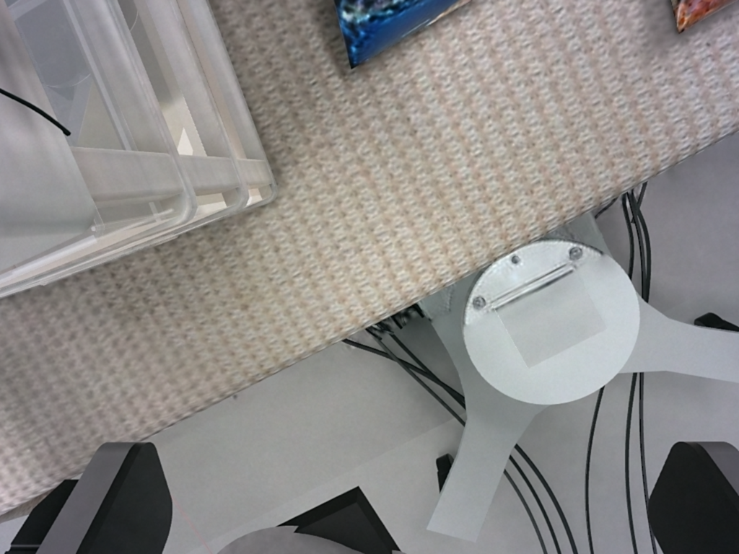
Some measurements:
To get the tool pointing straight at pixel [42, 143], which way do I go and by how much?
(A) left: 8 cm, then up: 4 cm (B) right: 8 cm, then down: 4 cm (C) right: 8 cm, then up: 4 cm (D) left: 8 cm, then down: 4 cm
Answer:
A
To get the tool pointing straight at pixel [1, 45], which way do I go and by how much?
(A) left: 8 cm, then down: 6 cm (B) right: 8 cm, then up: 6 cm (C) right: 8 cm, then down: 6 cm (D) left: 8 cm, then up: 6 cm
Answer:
D
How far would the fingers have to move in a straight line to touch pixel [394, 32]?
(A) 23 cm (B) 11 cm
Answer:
A
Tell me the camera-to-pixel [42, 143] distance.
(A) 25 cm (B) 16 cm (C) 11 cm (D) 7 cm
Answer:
C
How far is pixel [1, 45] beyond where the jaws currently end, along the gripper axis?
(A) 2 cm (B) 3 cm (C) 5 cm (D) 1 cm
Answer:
C
